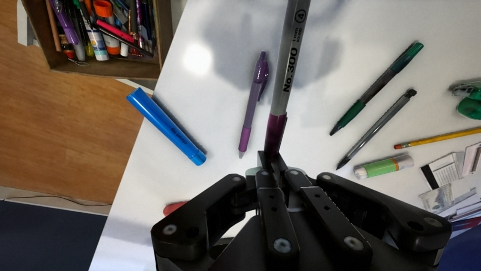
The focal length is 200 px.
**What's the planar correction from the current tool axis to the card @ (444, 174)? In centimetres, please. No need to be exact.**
Right by 34 centimetres / down by 9 centimetres.

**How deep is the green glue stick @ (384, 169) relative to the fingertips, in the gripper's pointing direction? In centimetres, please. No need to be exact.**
10 centimetres.

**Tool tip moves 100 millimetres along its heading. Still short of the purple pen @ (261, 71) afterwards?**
Nope.

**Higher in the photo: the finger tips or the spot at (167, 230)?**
The finger tips.

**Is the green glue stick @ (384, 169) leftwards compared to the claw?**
Nope.

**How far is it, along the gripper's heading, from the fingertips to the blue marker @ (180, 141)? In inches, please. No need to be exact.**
3 inches.

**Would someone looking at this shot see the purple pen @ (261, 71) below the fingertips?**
Nope.

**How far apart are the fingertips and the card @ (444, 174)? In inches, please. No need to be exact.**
15 inches.

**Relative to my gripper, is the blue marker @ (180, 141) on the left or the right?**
Left.

